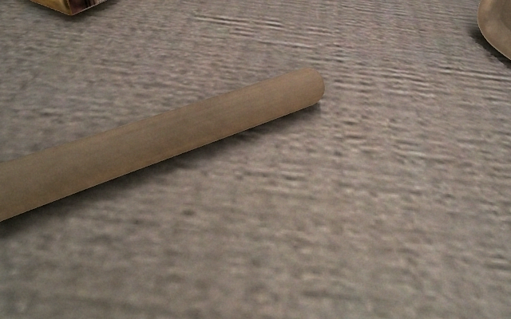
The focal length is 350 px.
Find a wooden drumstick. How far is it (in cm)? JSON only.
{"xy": [70, 171], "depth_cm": 9.5}
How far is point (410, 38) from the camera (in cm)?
19.2
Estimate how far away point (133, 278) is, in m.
0.090
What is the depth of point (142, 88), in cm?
14.2
